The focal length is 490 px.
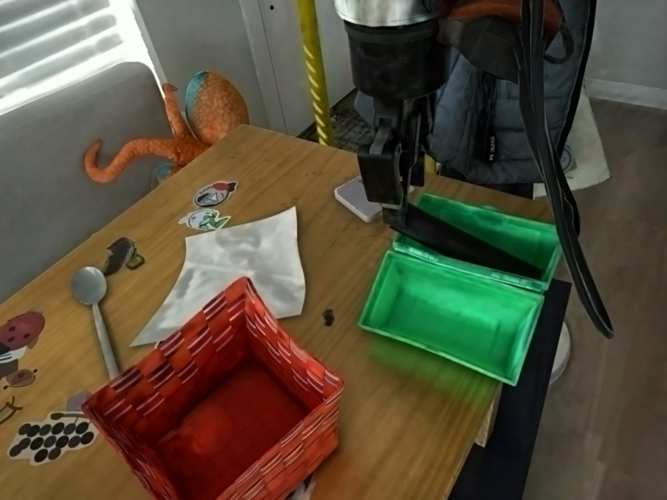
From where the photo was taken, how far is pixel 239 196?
63.9 cm

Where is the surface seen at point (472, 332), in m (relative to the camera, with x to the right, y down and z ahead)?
(0.124, 0.073, 0.436)

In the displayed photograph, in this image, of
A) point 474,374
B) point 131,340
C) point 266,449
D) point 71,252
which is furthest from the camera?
point 71,252

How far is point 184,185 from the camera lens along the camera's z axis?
673mm

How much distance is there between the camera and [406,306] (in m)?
0.464

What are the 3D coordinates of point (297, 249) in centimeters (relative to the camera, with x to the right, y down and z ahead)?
(-4.1, 0.0, 54.9)

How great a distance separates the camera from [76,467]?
0.401 m

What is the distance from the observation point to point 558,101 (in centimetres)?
86.1

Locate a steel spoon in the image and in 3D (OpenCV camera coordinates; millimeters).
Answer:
(92, 282), at (-269, 37, 547)

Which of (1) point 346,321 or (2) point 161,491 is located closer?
(2) point 161,491

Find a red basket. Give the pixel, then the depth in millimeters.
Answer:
(221, 379), 436 millimeters

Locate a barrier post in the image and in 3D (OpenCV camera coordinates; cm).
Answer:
(311, 27), at (-7.7, -78.3, 171.6)

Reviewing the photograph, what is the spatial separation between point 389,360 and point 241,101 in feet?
3.904

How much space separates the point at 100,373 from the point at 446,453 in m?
0.324

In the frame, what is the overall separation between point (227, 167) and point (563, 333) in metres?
1.222

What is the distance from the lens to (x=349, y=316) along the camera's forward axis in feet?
1.566

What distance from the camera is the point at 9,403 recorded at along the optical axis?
45.3 centimetres

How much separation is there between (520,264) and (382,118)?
200 mm

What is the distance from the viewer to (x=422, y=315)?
0.456m

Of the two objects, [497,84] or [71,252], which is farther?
[497,84]
